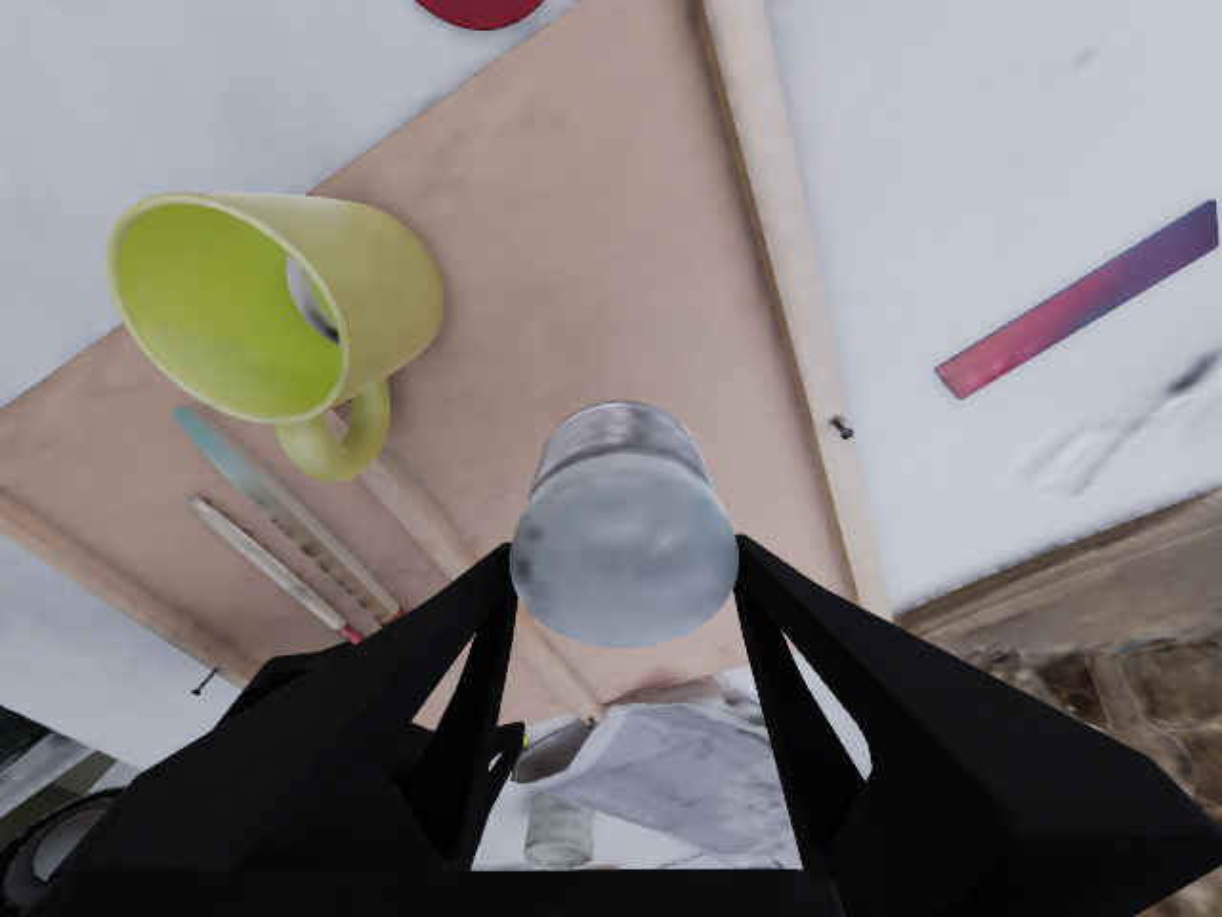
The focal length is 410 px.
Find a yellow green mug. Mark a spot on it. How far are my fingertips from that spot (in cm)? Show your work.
Where the fingertips would meet: pixel (623, 556), depth: about 11.6 cm
Yellow green mug: pixel (210, 302), depth: about 17.4 cm
Forward = object depth - fingertip depth = 17.4 - 11.6 = 5.8 cm
Right of the fingertips: about -17.2 cm
Down from the fingertips: about -9.3 cm
Total distance = sqrt(forward^2 + right^2 + down^2) = sqrt(5.8^2 + (-17.2)^2 + (-9.3)^2) = 20.4 cm
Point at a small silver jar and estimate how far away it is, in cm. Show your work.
Position in the image: (669, 438)
Opposite edges: (542, 450), (698, 447)
Size in pixels = sqrt((698 - 542)^2 + (450 - 447)^2) = 156 px
True size: about 5.0 cm
Distance from the camera = focal length * true size / size in pixels = 410 * 5.0 / 156 = 13.1 cm
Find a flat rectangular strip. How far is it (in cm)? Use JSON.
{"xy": [1009, 356], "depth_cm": 24.2}
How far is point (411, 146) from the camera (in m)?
0.194
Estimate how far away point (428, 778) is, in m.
0.083
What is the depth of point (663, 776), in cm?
46.1
